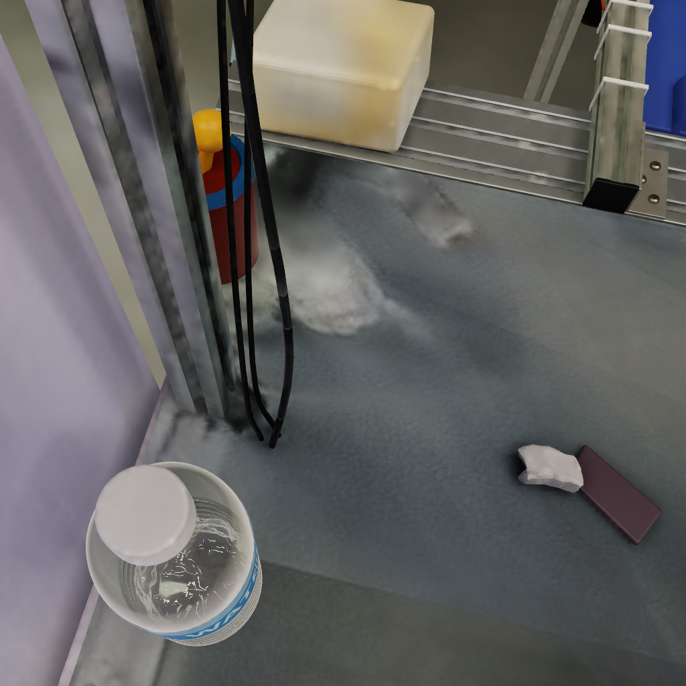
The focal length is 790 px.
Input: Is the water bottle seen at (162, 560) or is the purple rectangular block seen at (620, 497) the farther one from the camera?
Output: The purple rectangular block.
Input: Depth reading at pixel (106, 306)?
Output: About 429 millimeters.
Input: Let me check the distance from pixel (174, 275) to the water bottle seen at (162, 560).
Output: About 124 millimeters.
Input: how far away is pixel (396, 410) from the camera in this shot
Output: About 494 millimeters.
